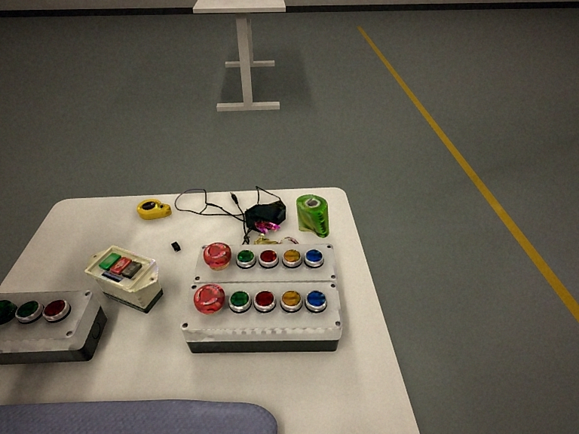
how long the grey button box near <235, 313> is in inches? Return JSON.

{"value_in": 8.0}

Tell me the distance between the camera and the cream switch box near <111, 268>. I need it in inches. Return JSON.

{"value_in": 19.3}

How far does the green roll near <315, 206> sit from the cream switch box near <111, 268> in inches? Return JSON.

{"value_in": 12.9}

Confirm or deny: the cream switch box near <111, 268> is wider than 8.6 in. Return JSON.

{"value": false}

How wide is the green roll near <315, 206>, so I know how far to open the claw in inches? Return JSON.

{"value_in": 2.2}

Find the true width of the grey button box near <235, 313>. I need it in inches. Return JSON.

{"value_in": 3.7}

Tell me which of the grey button box near <235, 313> and the green roll near <315, 206> sits nearer to the lens. Return JSON.

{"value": "grey button box"}

